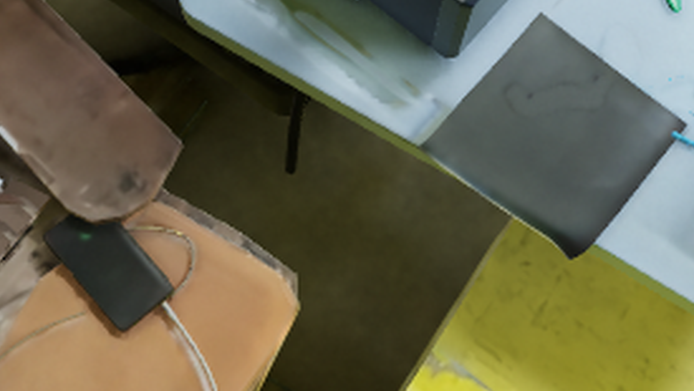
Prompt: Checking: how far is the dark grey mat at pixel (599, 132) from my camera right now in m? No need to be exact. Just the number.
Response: 1.20

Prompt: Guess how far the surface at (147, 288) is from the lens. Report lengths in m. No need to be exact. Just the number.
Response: 1.11

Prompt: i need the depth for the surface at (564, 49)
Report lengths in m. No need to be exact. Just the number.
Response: 1.23

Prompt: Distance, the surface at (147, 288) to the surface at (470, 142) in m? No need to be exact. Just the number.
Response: 0.47

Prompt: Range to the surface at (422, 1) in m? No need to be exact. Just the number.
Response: 1.14

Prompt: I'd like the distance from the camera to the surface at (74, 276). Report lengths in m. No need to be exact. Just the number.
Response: 1.11

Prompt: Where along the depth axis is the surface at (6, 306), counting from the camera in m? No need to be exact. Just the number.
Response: 1.14

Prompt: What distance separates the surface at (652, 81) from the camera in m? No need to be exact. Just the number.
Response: 1.22

